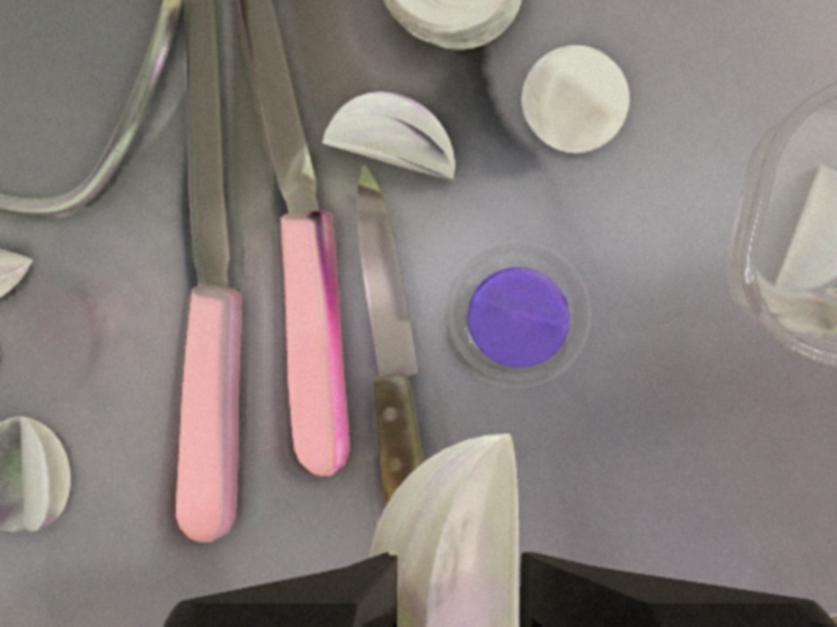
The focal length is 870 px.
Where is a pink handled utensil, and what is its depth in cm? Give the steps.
Position in the image: (219, 355)
Endpoints: (206, 541), (215, 14)
Size in the image = √((215 − 206)² + (541 − 14)²) = 527 px
Physical size ≈ 22.4 cm
Distance from the camera = focal length × physical size ÷ size in the image = 870 × 22.4 ÷ 527 = 37.0 cm
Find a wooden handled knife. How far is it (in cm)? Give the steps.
Position in the image: (402, 453)
Endpoints: (372, 335), (411, 331)
Size in the image = √((411 − 372)² + (335 − 331)²) = 39 px
Physical size ≈ 1.7 cm
Distance from the camera = focal length × physical size ÷ size in the image = 870 × 1.7 ÷ 39 = 37.9 cm
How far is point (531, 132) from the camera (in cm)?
35.9
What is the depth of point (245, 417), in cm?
38.7
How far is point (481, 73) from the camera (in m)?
0.359
